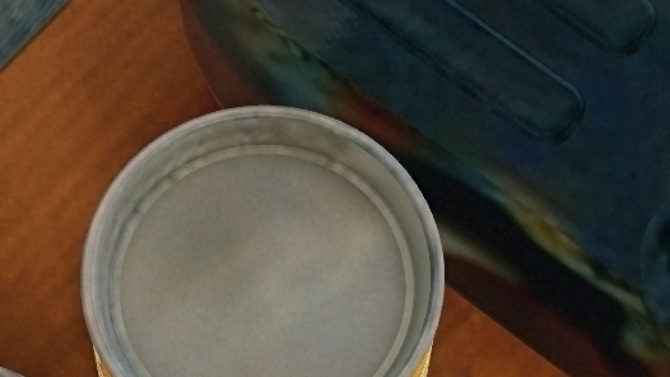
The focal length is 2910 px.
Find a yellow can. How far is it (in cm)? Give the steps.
Pixel: (306, 338)
Endpoints: (83, 307), (441, 307)
Size in pixels = 441 − 83 = 358 px
Actual size ≈ 6.5 cm
Distance from the camera = focal length × actual size ÷ size in pixels = 2910 × 6.5 ÷ 358 = 52.8 cm
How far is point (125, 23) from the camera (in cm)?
60.5
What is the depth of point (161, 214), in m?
0.54
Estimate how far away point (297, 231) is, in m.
0.54
